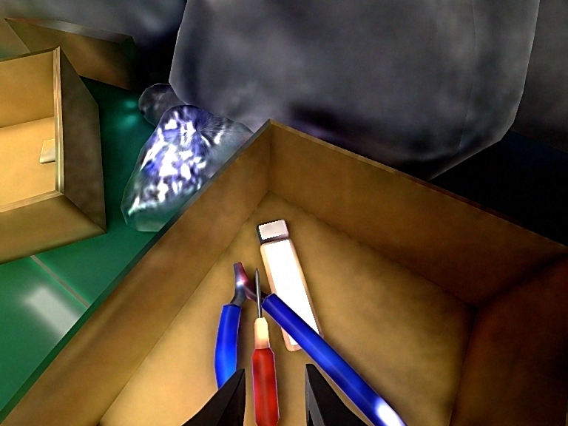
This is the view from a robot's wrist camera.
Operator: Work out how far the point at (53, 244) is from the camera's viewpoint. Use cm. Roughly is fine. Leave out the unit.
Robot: 21
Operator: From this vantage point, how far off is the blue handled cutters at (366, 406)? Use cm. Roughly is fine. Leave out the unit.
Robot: 15
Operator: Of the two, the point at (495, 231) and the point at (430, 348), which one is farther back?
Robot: point at (430, 348)
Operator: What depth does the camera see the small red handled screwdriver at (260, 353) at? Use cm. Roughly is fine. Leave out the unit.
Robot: 16
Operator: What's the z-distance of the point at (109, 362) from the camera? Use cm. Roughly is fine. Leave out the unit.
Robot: 15
